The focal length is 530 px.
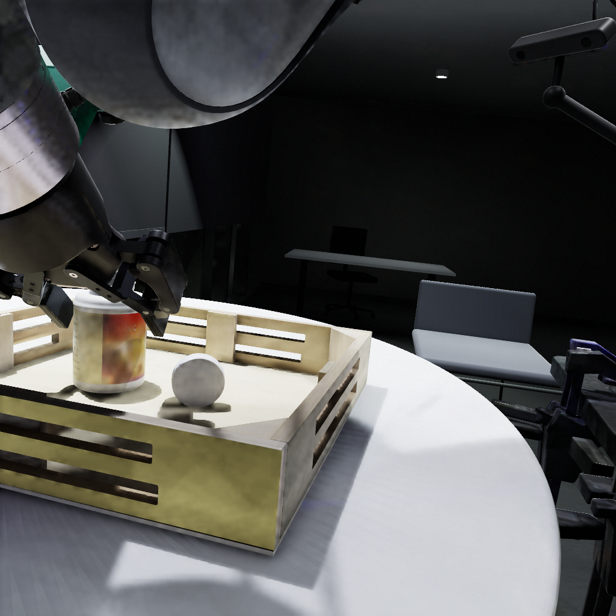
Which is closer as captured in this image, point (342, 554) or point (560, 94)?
point (342, 554)

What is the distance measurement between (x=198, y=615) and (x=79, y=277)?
0.712 feet

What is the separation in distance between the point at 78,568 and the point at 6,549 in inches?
1.39

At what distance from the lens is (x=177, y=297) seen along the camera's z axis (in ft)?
1.175

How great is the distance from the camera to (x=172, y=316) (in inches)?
28.67

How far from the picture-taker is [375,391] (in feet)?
1.590

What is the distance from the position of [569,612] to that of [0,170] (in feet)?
6.838

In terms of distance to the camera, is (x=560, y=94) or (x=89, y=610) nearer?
(x=89, y=610)

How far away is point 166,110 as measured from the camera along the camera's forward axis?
0.173m

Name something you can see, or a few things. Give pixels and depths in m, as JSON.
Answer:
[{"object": "white cap", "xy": [190, 387], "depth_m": 0.396}, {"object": "seat", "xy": [482, 323], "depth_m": 1.855}]

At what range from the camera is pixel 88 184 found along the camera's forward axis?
29.7 cm

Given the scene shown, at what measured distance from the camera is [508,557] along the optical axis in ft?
0.830

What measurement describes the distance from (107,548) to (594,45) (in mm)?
891

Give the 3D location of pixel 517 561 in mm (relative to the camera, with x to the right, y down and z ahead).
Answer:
(100, 120, 251)

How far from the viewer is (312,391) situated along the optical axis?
0.308 m

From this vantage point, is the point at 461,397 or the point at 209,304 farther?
the point at 209,304

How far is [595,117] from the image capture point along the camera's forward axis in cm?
84.0

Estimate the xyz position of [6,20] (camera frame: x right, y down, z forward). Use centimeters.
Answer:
(-12.3, -11.7, 21.5)
